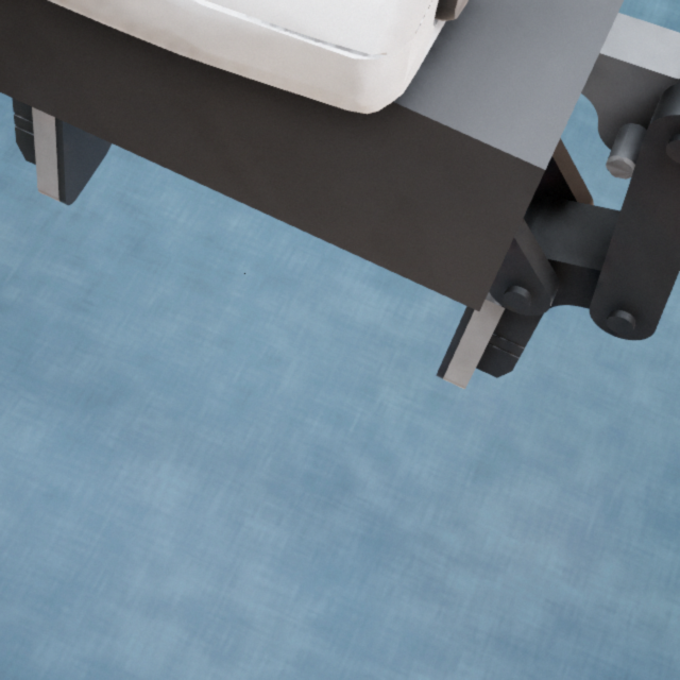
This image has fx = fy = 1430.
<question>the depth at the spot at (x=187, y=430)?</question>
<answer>approximately 52.8 cm</answer>
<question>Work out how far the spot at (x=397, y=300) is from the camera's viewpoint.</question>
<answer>approximately 57.4 cm</answer>
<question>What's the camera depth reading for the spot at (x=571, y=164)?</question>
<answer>approximately 25.8 cm</answer>
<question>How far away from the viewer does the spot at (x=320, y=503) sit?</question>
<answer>approximately 52.1 cm</answer>
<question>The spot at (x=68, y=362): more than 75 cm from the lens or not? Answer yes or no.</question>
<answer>no</answer>
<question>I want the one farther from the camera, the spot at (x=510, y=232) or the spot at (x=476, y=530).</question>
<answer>the spot at (x=476, y=530)</answer>
